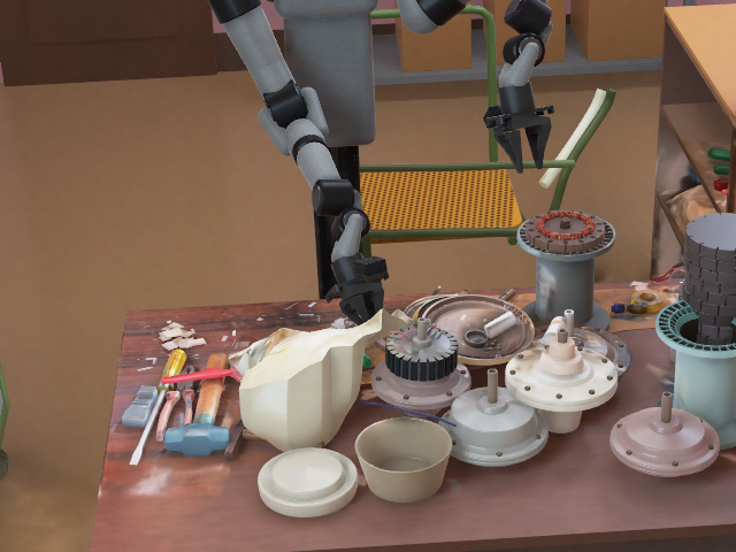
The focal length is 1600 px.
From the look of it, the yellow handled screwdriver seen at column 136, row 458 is 2.45 meters from the camera.
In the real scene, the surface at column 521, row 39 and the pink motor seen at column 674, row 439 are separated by 0.74 meters, point to point.
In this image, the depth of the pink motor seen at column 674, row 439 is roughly 2.32 meters.
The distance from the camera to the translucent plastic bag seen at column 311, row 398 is 2.41 meters.
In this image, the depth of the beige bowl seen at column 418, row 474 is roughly 2.29 meters.
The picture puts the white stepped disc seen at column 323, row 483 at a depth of 2.32 meters.
